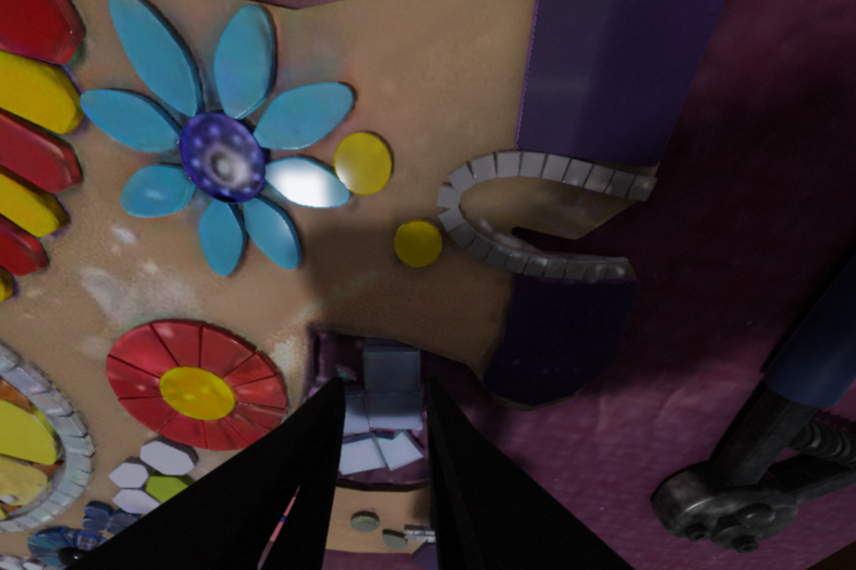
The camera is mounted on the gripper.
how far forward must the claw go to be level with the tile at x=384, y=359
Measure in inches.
Roughly 0.3in.

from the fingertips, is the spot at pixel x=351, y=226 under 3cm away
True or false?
False.

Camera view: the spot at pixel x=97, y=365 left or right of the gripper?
Left.

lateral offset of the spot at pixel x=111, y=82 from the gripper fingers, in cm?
5.8cm left.

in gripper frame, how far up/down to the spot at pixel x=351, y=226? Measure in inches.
2.1in up.

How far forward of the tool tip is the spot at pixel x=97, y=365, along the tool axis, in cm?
Roughly 0.7cm.

